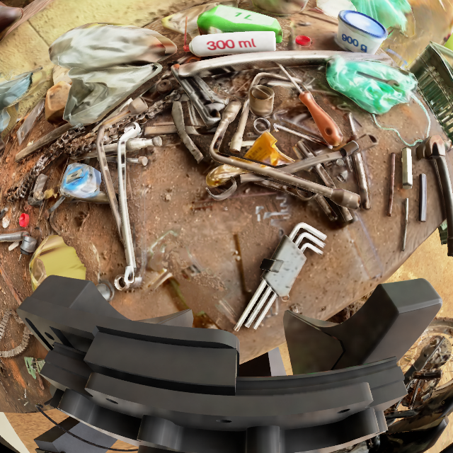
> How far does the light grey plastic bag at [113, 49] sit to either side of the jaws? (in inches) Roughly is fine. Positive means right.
-9
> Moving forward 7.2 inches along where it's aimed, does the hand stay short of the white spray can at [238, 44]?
yes
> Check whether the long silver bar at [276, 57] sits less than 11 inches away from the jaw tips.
no
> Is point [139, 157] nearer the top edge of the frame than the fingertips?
yes
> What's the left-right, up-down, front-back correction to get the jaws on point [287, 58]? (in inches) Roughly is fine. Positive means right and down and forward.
(3, -10, 13)
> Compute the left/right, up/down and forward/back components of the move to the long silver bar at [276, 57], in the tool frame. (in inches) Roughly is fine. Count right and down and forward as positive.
(3, -10, 13)
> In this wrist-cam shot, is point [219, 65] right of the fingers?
no
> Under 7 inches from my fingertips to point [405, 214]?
no
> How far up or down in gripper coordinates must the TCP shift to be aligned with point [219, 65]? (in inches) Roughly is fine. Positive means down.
-9
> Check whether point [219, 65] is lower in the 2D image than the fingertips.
no
